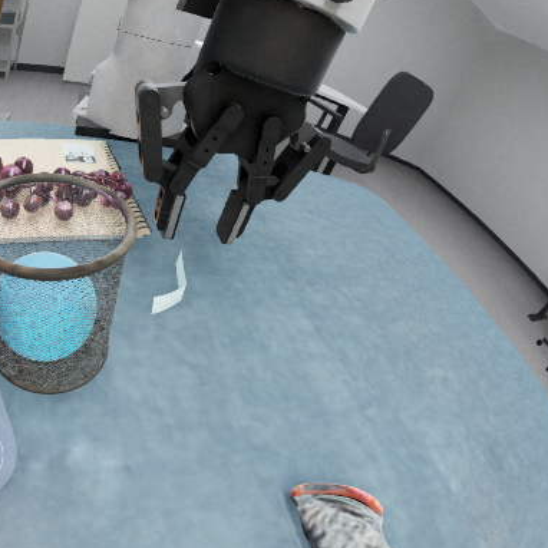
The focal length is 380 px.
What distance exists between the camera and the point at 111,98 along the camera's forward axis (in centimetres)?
44.6

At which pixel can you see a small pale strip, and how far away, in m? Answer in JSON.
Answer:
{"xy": [167, 299], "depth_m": 0.268}

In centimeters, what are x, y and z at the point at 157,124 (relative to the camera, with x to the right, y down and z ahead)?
(-6.4, -8.6, 19.6)

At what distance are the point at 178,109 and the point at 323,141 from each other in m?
0.346

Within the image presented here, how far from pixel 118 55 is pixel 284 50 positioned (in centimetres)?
37.5

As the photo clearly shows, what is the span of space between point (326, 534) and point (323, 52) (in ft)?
0.839

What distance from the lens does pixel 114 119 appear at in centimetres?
45.7

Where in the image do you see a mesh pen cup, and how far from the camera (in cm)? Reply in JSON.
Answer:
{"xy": [53, 274], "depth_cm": 12.9}

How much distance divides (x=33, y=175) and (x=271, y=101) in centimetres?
14.4

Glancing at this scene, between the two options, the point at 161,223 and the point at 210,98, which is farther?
the point at 161,223

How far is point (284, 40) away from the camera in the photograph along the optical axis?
16.8 centimetres

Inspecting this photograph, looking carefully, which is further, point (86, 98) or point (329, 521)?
point (86, 98)

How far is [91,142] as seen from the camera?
42.2 cm

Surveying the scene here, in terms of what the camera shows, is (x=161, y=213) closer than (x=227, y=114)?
No

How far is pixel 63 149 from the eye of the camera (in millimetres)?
382

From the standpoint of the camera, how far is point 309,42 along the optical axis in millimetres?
172

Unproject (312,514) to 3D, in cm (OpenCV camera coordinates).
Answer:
(2.3, 12.9, 17.6)

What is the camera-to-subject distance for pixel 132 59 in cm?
42.0

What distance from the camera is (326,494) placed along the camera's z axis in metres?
0.193
